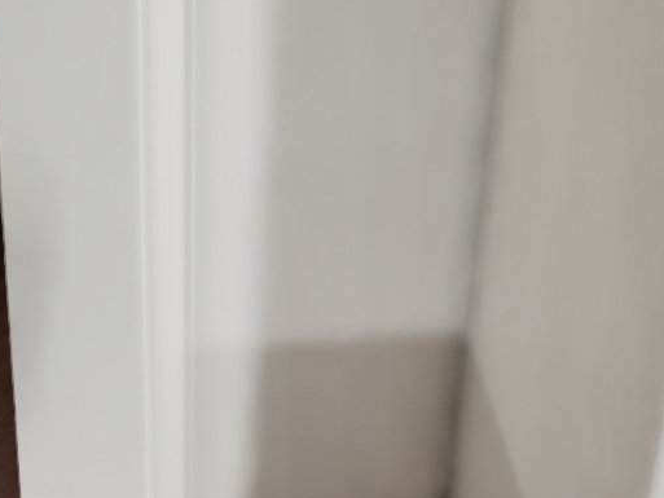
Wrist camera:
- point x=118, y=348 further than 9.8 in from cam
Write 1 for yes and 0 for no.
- 0
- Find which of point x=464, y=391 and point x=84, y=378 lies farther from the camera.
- point x=464, y=391
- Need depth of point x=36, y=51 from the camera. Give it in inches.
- about 4.5 in
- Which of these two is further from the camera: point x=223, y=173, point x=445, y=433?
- point x=445, y=433
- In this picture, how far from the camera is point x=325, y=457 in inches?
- about 7.9 in
